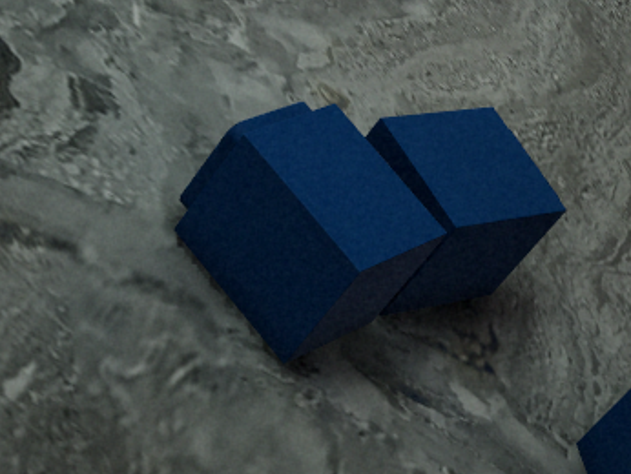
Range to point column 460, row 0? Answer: 59.6 centimetres
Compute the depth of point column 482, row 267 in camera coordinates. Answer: 49.4 centimetres
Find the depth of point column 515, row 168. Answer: 49.4 centimetres
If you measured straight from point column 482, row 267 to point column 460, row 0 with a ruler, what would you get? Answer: 12.5 centimetres
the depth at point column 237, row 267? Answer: 45.9 centimetres
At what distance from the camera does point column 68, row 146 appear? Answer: 47.0 centimetres
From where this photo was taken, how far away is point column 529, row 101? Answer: 58.1 centimetres
